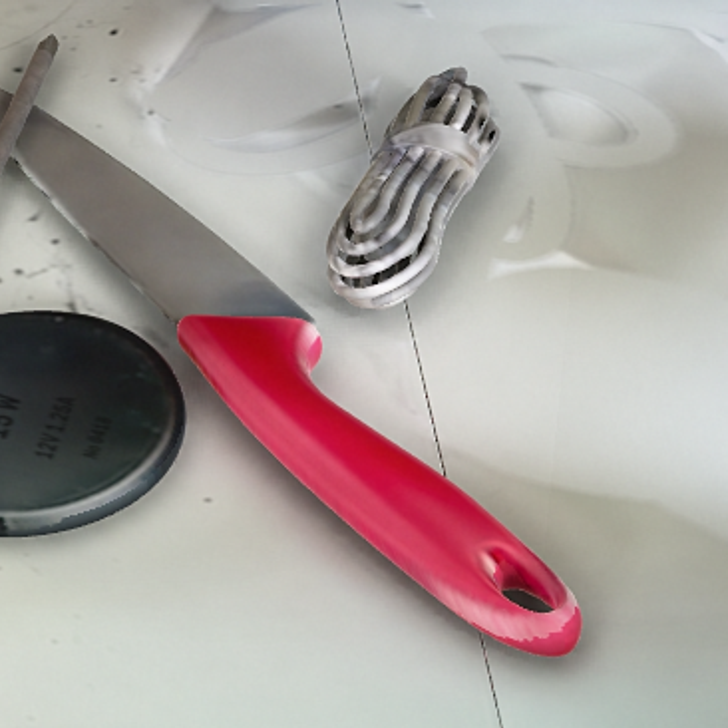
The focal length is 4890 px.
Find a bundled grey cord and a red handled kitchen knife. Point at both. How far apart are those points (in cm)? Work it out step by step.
Bundled grey cord: pixel (428, 164), depth ≈ 133.9 cm
Red handled kitchen knife: pixel (464, 538), depth ≈ 123.2 cm
Offset in the image plane ≈ 10.0 cm
Depth offset = 133.9 − 123.2 = 10.7 cm
Total distance = √(offset in the image plane² + depth offset²) = √(10.0² + 10.7²) = 14.6 cm
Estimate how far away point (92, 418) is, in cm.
128.7
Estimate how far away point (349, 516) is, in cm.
125.1
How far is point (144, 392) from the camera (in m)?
1.29
